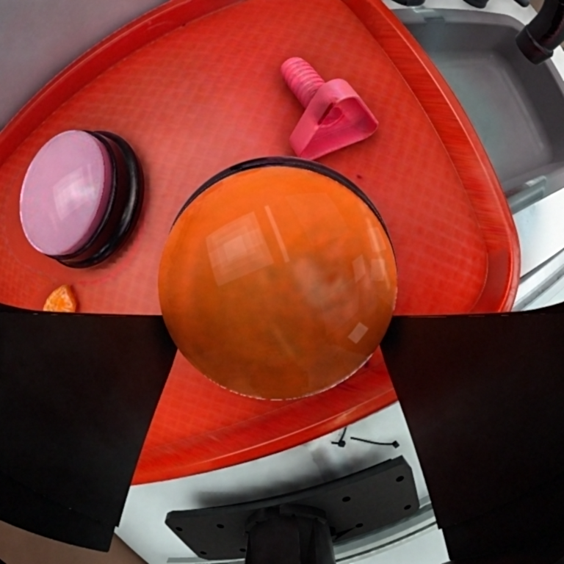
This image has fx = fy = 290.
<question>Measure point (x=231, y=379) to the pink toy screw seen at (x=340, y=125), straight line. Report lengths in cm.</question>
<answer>13.6</answer>
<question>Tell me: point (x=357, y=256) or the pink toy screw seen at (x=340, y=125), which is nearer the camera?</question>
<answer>point (x=357, y=256)</answer>
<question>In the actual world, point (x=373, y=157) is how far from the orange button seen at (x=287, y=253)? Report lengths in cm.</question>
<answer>11.1</answer>
